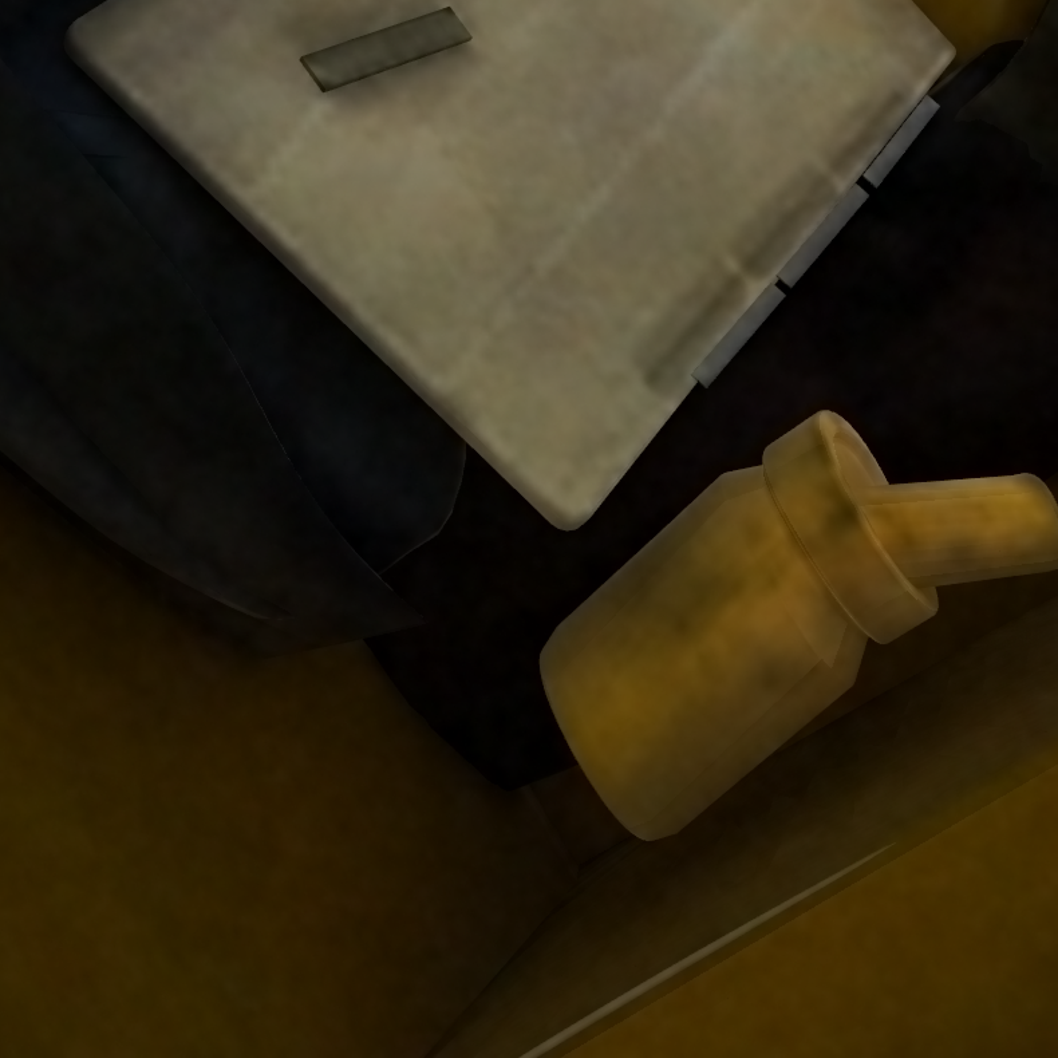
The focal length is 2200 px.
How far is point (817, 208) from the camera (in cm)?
75.0
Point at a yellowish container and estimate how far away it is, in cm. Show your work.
Location: (786, 591)
Edges: (568, 744), (950, 479)
Span in pixels = sqrt((950 - 568)^2 + (744 - 479)^2) = 465 px
True span: about 14.6 cm
Distance = focal length * true span / span in pixels = 2200 * 14.6 / 465 = 69.1 cm
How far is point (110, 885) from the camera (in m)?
0.580
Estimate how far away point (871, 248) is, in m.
0.786
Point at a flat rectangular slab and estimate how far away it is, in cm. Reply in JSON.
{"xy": [569, 46], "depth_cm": 72.3}
